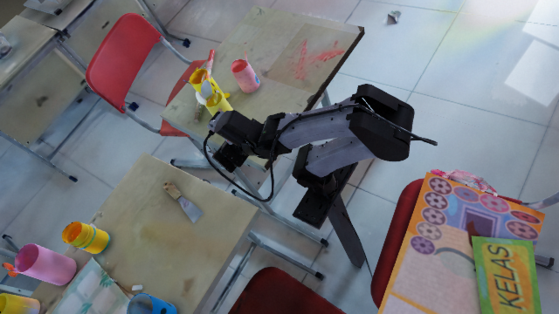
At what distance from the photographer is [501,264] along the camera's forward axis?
1.01 m

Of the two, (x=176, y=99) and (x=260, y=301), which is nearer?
(x=260, y=301)

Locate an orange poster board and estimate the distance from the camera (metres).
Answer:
(424, 273), 1.075 metres

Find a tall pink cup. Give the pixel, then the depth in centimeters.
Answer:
[36,263], 97.2 centimeters

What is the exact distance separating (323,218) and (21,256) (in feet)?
2.69

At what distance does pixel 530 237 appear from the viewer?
104.6cm

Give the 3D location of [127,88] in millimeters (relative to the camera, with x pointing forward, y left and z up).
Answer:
(1691, 685, 310)

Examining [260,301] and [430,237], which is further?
[260,301]

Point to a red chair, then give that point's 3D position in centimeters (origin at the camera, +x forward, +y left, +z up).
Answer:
(127, 51), at (171.2, 69.4, 48.2)

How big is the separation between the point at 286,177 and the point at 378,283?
2.431ft

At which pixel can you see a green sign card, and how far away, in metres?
(497, 292), 0.985 metres

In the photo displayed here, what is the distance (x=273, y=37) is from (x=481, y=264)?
993 mm

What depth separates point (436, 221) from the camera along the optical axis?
1.13 metres

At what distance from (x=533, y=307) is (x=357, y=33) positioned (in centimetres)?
93.3

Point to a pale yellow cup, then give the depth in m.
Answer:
[210, 102], 1.125 m

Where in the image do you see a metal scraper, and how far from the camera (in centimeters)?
(192,212), 106.6 centimeters

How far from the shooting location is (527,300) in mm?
959

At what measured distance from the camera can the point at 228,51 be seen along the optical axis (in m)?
1.41

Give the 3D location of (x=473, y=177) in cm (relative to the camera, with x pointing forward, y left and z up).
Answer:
(117.3, -60.9, -6.4)

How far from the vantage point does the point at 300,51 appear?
1.29 m

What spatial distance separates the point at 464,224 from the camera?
43.50 inches

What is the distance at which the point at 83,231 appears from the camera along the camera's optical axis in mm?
1018

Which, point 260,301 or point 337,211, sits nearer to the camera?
point 337,211
